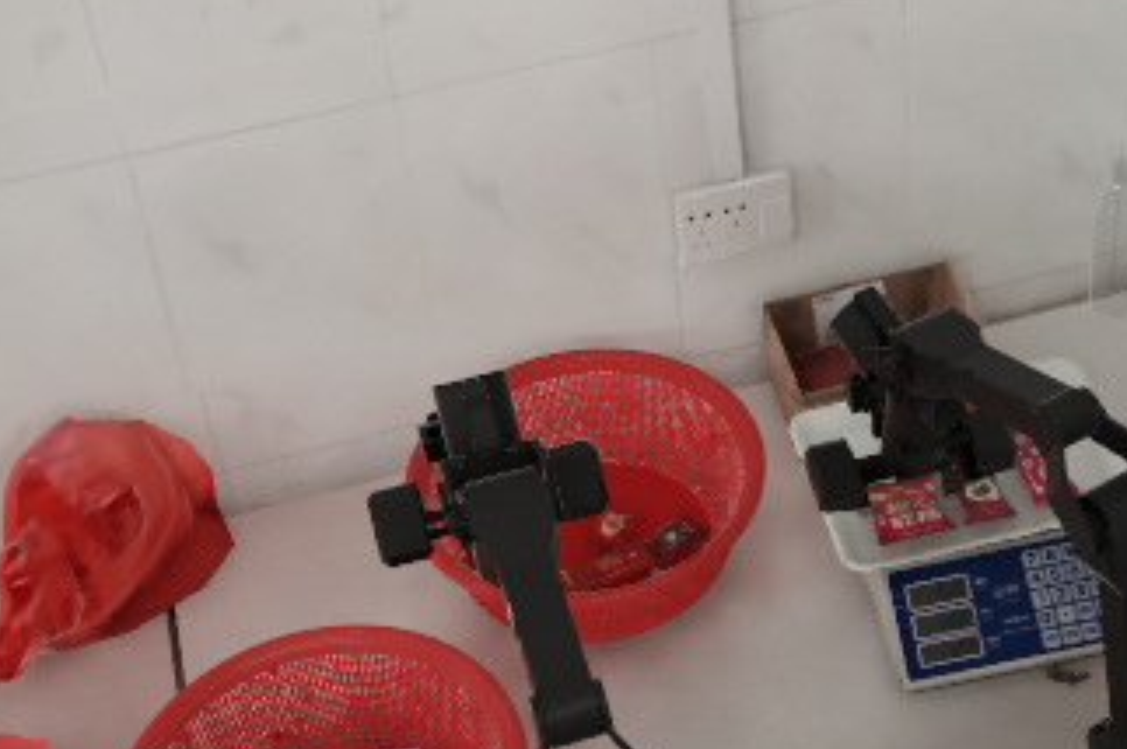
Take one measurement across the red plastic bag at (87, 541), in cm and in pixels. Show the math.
True size ≈ 21.1 cm
Edges: (41, 434), (126, 632)
Size in pixels = √((126 − 41)² + (632 − 434)²) = 215 px
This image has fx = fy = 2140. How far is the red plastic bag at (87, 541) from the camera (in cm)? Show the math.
Distance = focal length × true size / size in pixels = 2140 × 21.1 / 215 = 210.0 cm
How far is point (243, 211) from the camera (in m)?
1.99
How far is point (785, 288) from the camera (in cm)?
225.0
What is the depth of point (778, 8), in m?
2.03
